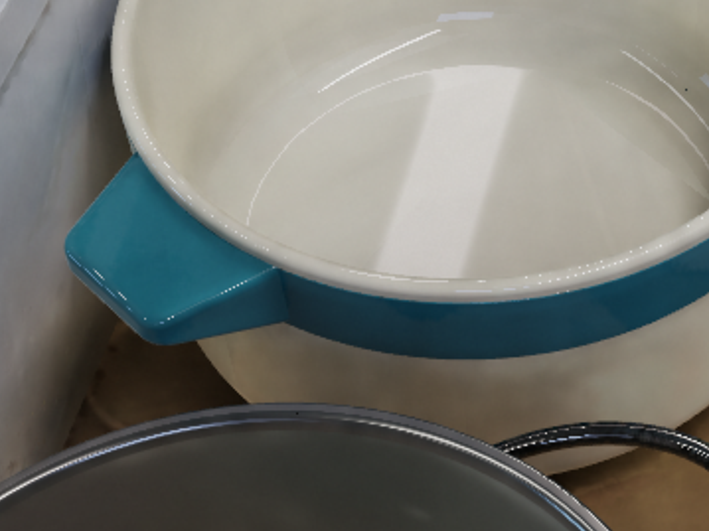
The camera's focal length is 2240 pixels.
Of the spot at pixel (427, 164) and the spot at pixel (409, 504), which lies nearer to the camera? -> The spot at pixel (409, 504).
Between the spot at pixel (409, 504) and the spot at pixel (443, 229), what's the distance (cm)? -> 10.0 centimetres.
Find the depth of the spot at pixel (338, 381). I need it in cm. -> 37.4 centimetres.
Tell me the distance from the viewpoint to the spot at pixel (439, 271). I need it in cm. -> 42.2 centimetres.
